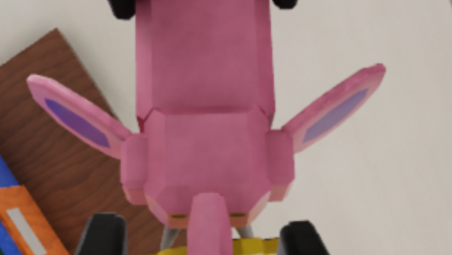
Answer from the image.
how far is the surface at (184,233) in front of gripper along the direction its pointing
11.7 centimeters

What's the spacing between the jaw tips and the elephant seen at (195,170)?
2.8 centimeters

